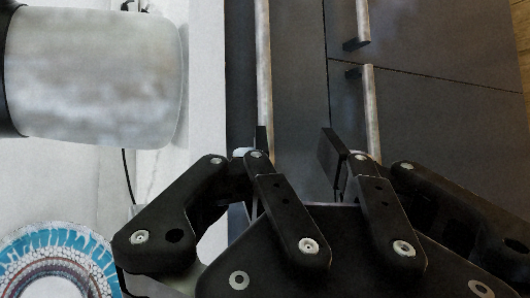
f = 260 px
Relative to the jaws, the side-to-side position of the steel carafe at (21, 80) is 8.3 inches left.
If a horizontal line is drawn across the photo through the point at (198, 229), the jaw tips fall above it.
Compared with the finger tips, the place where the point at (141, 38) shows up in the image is higher.
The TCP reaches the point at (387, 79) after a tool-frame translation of 7.4 inches right, 0.7 inches down and 9.8 inches forward.
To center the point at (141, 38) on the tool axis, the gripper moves 5.0 inches left and 2.2 inches up.
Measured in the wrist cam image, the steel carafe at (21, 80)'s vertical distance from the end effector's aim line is 1.0 inches up.
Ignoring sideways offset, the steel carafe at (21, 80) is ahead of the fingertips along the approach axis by 1.9 inches.
